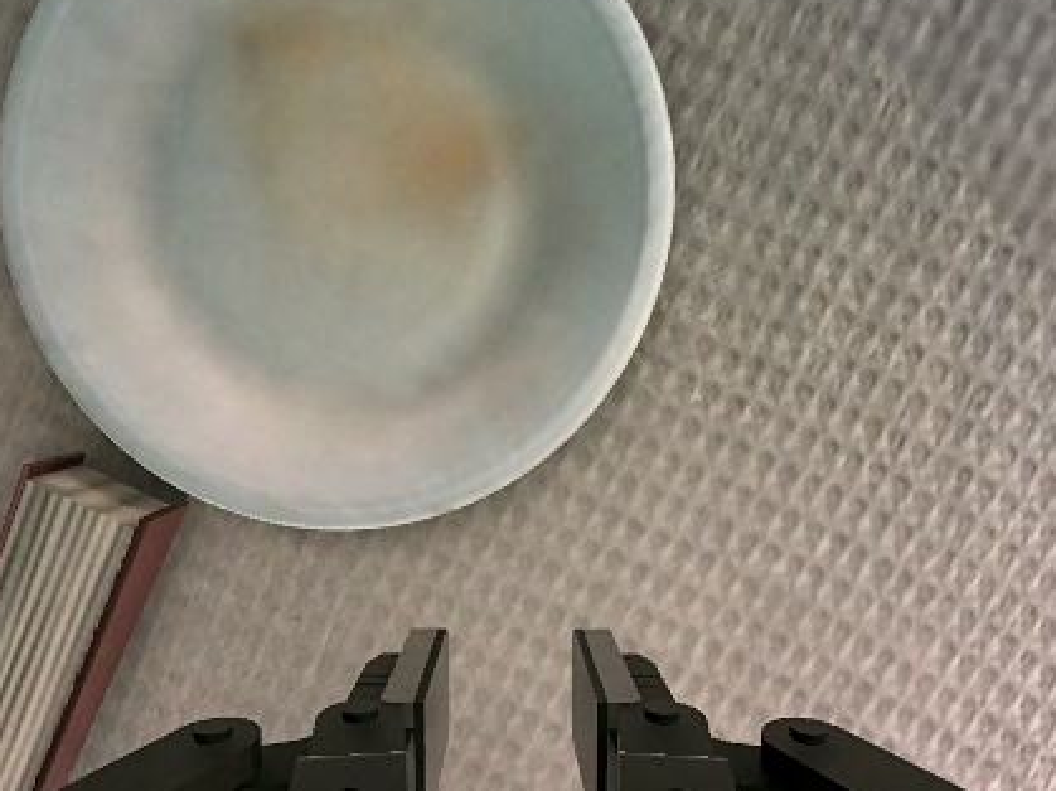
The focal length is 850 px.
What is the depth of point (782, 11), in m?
0.23
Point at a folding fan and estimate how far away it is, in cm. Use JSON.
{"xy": [86, 520], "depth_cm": 21.6}
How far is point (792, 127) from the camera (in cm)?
23.1
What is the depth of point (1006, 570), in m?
0.25
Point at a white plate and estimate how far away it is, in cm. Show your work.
Pixel: (182, 207)
Opposite edges: (0, 225), (672, 225)
Apparent span = 672 - 0 = 672 px
True span ≈ 17.1 cm
Depth = focal length × true span / apparent span = 850 × 17.1 / 672 = 21.6 cm
